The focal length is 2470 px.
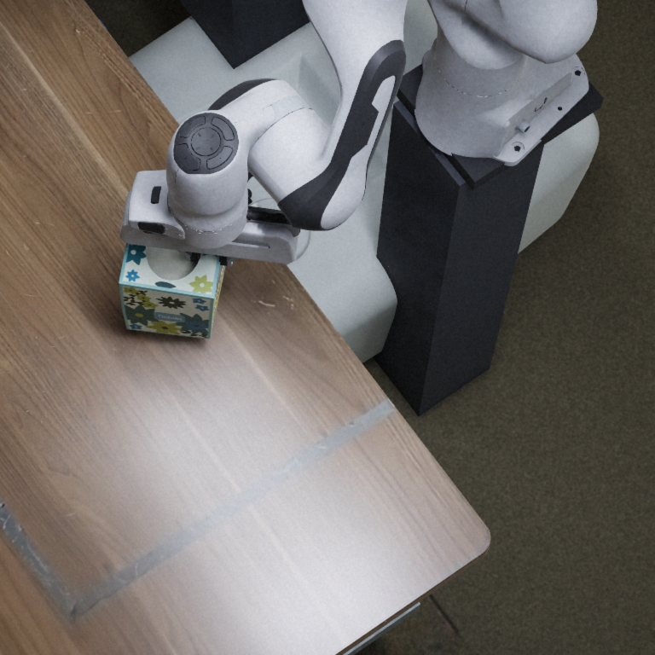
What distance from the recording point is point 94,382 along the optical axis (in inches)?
117.12

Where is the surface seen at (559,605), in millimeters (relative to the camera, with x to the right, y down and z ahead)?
(353, 423, 3772)

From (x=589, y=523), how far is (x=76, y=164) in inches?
45.23

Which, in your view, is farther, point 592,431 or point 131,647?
point 592,431

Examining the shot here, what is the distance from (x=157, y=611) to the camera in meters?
2.872

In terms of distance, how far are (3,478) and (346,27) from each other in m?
0.758

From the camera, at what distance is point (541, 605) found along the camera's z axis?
377.1 cm

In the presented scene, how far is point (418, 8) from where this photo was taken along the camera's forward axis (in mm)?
3726

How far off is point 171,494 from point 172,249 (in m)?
0.305

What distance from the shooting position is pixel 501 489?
151.13 inches

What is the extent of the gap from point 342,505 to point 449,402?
983 millimetres

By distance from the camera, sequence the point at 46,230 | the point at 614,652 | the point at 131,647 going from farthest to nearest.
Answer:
the point at 614,652, the point at 46,230, the point at 131,647

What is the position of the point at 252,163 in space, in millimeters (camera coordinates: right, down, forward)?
(-80, -177, 2660)

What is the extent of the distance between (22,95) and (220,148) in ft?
1.960

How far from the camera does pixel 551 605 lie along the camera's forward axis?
12.374 feet

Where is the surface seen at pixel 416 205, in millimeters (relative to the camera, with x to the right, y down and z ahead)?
(118, -162, 3279)

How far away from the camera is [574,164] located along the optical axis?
12.120 ft

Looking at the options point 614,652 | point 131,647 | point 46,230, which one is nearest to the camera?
point 131,647

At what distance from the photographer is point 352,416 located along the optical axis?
9.735 ft

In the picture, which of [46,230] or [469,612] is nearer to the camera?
[46,230]

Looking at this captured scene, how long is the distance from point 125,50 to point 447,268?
3.257ft

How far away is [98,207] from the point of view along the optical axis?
3.061m

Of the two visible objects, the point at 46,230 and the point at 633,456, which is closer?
the point at 46,230
